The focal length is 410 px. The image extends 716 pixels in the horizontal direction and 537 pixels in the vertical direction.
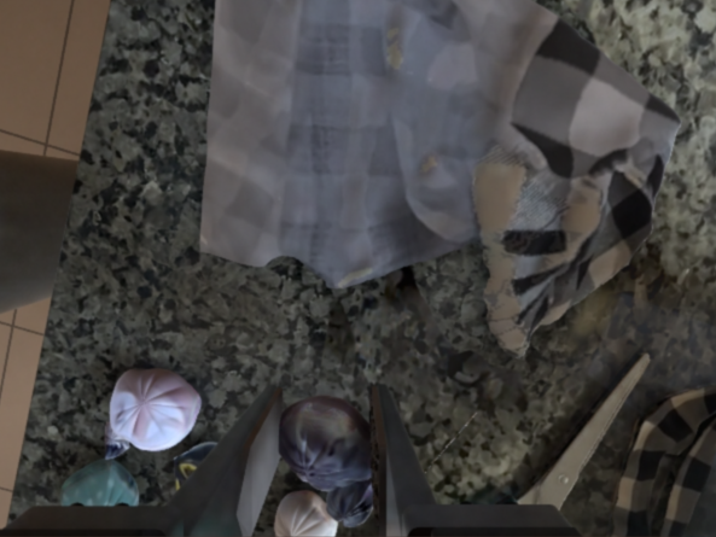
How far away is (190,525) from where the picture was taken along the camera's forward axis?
0.246ft

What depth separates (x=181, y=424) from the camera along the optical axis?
193 mm

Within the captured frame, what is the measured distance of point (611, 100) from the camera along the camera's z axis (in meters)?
0.182

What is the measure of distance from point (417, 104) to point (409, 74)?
1.3 cm

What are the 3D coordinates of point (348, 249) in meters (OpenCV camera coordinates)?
(-0.005, -0.010, 0.201)

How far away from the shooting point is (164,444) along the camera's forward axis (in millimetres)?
190

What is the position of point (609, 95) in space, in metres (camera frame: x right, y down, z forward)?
(0.110, -0.076, 0.181)

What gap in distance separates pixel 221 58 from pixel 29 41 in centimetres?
104.8

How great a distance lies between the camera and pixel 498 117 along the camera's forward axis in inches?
7.36

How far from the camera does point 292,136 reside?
191 millimetres

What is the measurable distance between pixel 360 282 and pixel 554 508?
14.2 centimetres

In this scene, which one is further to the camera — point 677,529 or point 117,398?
point 677,529

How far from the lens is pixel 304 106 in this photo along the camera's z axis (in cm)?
18.8

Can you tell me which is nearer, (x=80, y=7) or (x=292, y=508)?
(x=292, y=508)

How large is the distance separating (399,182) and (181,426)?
0.154 m

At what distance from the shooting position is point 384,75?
0.189 m

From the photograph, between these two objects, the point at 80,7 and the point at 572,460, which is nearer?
the point at 572,460

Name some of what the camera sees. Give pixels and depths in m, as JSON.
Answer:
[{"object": "dark grey fabric puff", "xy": [332, 465], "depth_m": 0.134}, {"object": "teal handled scissors", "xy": [558, 485], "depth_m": 0.221}, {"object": "long checkered fabric strip", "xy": [639, 478], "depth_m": 0.223}, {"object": "pale lilac fabric puff", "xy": [161, 413], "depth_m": 0.188}]
